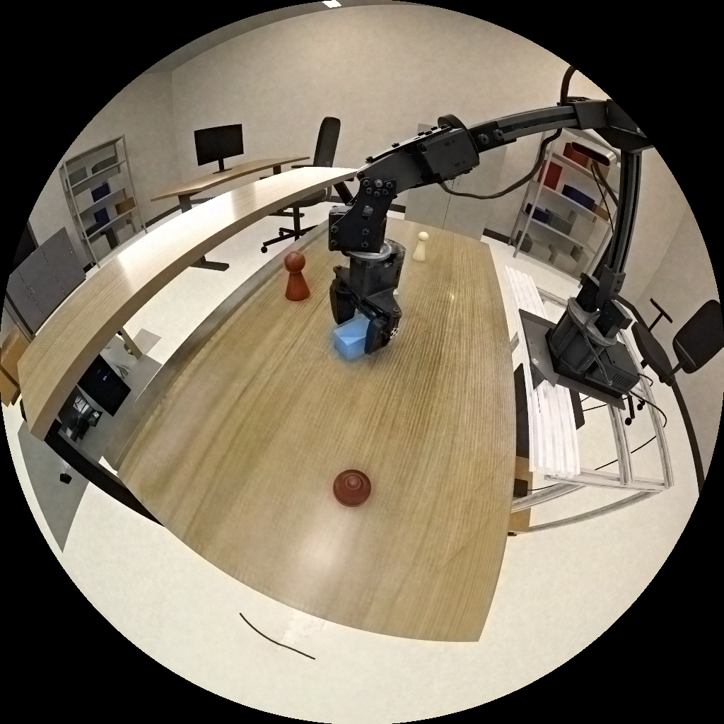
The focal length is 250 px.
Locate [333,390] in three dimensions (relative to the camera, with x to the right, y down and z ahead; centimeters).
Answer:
(-3.0, 3.0, 26.4)

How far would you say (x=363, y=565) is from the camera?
157 millimetres

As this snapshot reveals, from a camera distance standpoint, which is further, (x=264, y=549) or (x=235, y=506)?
(x=235, y=506)

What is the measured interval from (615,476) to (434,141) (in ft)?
1.59

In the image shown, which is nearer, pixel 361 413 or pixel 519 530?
pixel 361 413

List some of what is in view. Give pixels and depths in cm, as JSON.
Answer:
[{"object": "red pawn", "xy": [291, 260], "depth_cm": 30.7}]

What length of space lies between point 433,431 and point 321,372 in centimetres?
13.7

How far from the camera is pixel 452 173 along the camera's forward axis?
0.410 feet

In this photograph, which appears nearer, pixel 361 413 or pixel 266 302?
pixel 361 413

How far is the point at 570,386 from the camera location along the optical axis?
0.952 feet

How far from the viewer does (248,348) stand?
0.958 feet

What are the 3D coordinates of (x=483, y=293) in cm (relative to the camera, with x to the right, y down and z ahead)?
(22.4, -12.7, 41.3)

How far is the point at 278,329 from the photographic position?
317mm

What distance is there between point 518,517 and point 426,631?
2.482ft

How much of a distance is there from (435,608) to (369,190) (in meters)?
0.33

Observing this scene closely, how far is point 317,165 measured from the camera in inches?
50.96

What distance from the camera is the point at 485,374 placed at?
0.29 metres

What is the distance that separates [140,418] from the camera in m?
0.21
